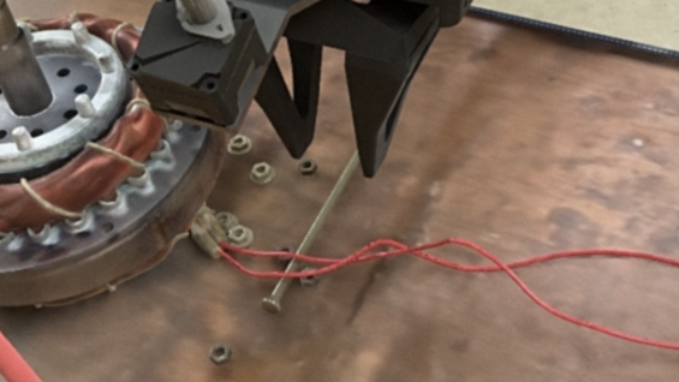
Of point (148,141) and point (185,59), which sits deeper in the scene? Point (148,141)
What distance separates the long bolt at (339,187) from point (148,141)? 8.9 cm
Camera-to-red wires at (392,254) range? 39.0 cm
